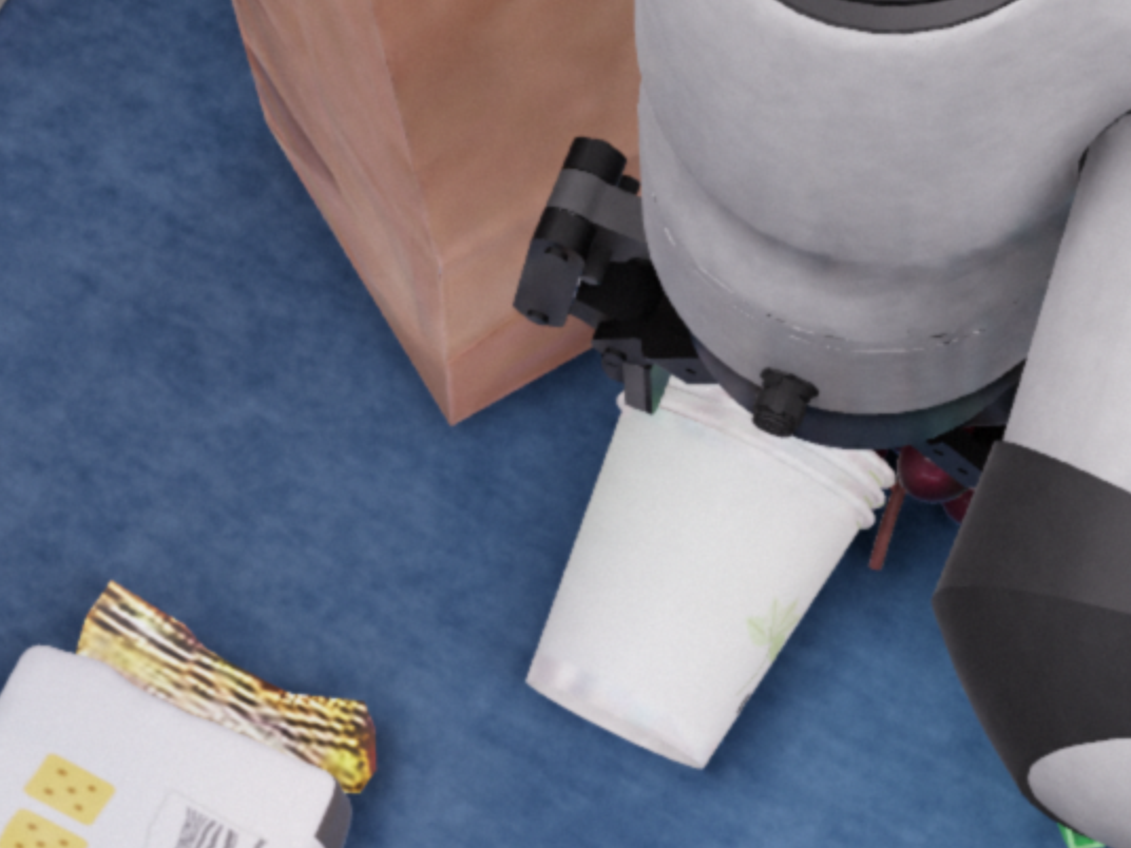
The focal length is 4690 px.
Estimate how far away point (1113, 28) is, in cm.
74.5
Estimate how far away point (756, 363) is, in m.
0.880
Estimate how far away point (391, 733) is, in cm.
127.0
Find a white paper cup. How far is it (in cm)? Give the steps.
Location: (684, 602)
Endpoints: (579, 531), (788, 636)
Apparent size = √((788 - 579)² + (636 - 531)²) = 234 px
Real size ≈ 6.2 cm
Depth = focal length × real size / apparent size = 4690 × 6.2 / 234 = 124.3 cm
